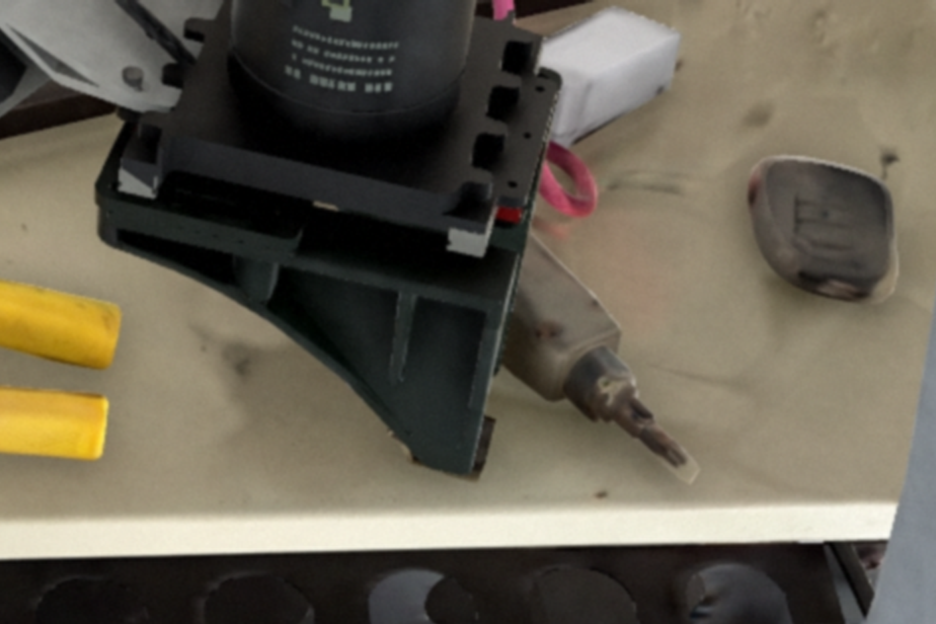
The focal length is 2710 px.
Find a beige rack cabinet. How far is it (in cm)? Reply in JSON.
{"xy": [702, 530], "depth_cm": 73.8}
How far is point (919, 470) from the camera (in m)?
0.43
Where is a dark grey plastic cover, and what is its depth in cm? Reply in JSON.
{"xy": [822, 214], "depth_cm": 81.4}
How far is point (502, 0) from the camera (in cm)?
79.6
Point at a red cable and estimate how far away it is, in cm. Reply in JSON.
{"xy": [579, 202], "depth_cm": 78.5}
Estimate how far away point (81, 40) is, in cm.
64.4
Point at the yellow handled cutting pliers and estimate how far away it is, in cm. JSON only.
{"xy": [56, 322], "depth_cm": 72.9}
